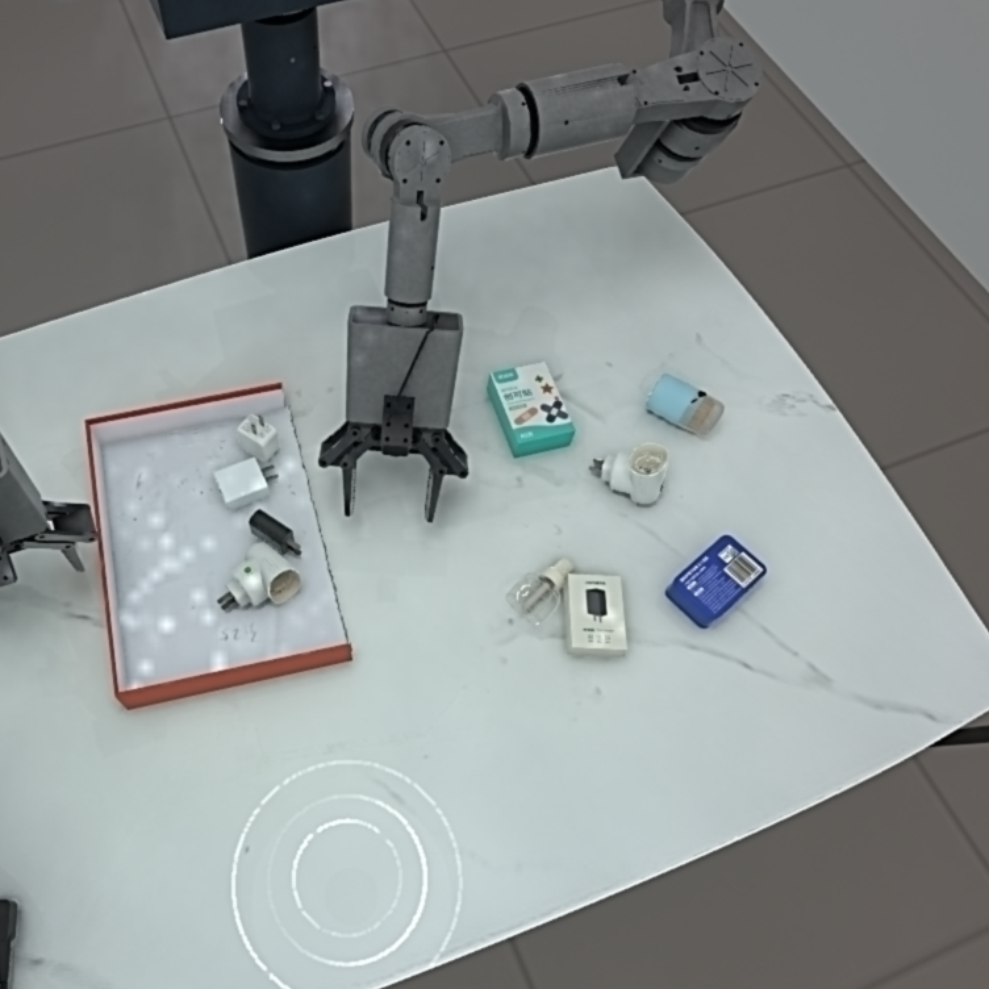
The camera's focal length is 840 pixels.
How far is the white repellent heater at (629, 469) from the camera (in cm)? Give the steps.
Physical size ≈ 5.6 cm
Opposite edges: (618, 490), (645, 443)
Apparent size = √((645 - 618)² + (490 - 443)²) = 54 px
Depth = focal length × physical size / apparent size = 840 × 5.6 / 54 = 87.1 cm
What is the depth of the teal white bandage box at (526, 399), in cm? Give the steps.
Physical size ≈ 10.2 cm
Opposite edges: (514, 368), (547, 451)
Apparent size = √((547 - 514)² + (451 - 368)²) = 89 px
Depth = focal length × physical size / apparent size = 840 × 10.2 / 89 = 96.3 cm
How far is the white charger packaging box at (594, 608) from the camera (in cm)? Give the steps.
Physical size ≈ 8.1 cm
Opposite edges: (592, 574), (597, 656)
Apparent size = √((597 - 592)² + (656 - 574)²) = 82 px
Depth = focal length × physical size / apparent size = 840 × 8.1 / 82 = 83.0 cm
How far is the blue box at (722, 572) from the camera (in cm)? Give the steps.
Physical size ≈ 9.1 cm
Opposite edges: (683, 612), (746, 549)
Apparent size = √((746 - 683)² + (612 - 549)²) = 89 px
Depth = focal length × physical size / apparent size = 840 × 9.1 / 89 = 85.9 cm
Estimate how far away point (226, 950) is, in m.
0.715
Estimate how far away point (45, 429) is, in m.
0.949
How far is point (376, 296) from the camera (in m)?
1.040
